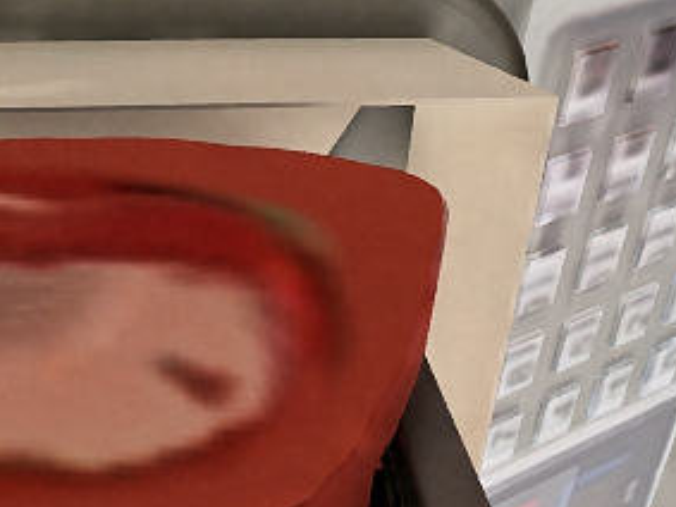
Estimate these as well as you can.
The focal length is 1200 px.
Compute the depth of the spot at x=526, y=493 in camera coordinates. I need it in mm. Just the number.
317
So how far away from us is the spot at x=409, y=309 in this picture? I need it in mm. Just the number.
119
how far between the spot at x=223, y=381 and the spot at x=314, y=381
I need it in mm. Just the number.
8
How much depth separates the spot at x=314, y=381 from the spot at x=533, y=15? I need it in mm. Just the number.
115
